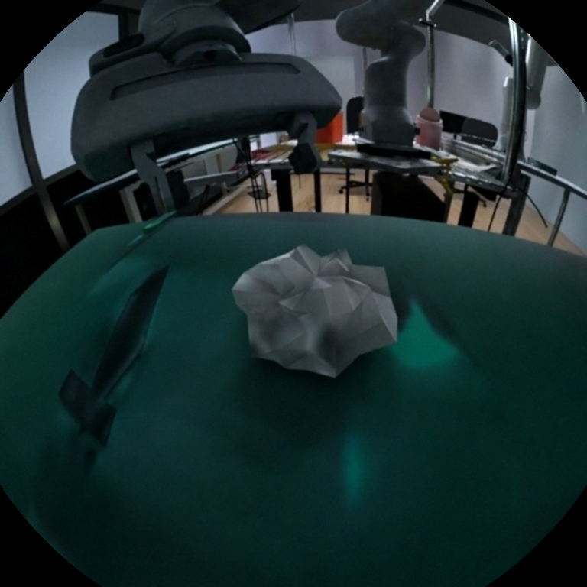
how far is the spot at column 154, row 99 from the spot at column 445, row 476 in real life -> Approx. 25.2 cm.
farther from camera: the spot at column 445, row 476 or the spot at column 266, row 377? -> The spot at column 266, row 377.
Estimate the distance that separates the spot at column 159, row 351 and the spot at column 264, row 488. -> Approx. 10.8 cm.
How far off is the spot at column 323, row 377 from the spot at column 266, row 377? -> Approx. 3.1 cm.
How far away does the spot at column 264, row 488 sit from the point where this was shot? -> Approx. 7.9 cm.
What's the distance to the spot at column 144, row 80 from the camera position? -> Approx. 9.3 cm.
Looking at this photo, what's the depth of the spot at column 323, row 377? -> Approx. 12.2 cm.
